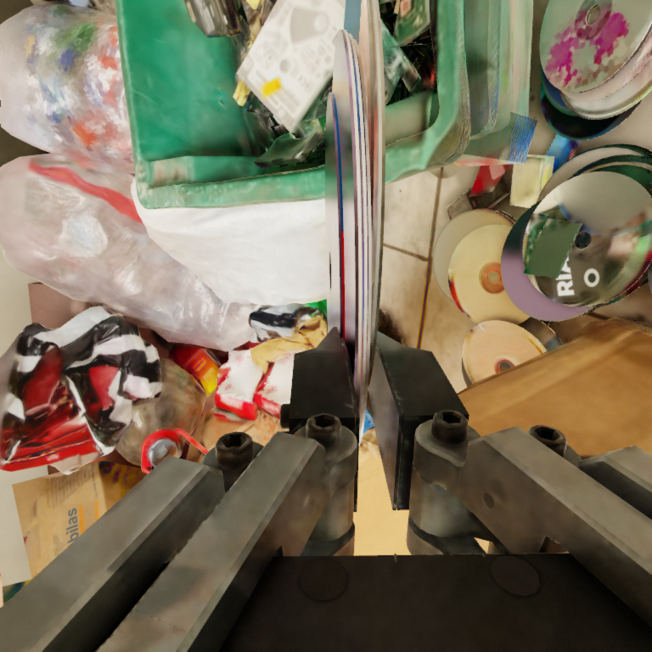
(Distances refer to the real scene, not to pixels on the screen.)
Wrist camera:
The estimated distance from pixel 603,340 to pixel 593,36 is twenty-seven centimetres.
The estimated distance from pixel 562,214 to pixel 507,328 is fourteen centimetres.
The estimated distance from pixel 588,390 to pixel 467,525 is twenty-nine centimetres.
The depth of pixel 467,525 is seven centimetres.
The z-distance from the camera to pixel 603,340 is forty centimetres.
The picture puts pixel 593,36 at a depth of forty centimetres.
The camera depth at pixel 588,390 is thirty-two centimetres.
